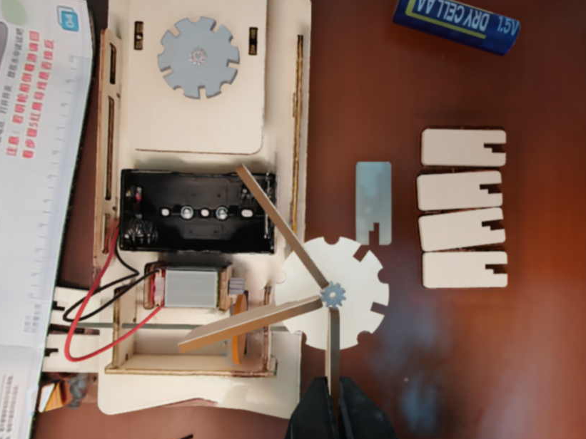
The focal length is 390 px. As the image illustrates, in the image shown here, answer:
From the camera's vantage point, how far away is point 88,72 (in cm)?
16.2

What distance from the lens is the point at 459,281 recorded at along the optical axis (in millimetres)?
160

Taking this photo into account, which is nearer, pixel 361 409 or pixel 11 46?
pixel 361 409

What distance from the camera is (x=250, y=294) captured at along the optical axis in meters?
0.158

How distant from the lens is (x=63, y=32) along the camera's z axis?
160 millimetres

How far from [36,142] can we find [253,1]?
0.102 metres

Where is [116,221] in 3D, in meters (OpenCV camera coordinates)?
(-0.072, 0.001, 0.160)

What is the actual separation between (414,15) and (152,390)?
185 mm

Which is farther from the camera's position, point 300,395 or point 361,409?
point 300,395

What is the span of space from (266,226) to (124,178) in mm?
57

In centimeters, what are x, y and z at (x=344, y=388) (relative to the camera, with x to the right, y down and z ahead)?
(1.2, 3.9, 8.8)

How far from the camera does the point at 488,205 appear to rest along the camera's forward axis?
0.530 feet

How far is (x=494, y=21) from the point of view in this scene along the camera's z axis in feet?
0.503

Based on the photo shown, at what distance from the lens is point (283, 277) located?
0.159m

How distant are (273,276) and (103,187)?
7.4 cm

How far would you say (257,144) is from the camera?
0.464 ft
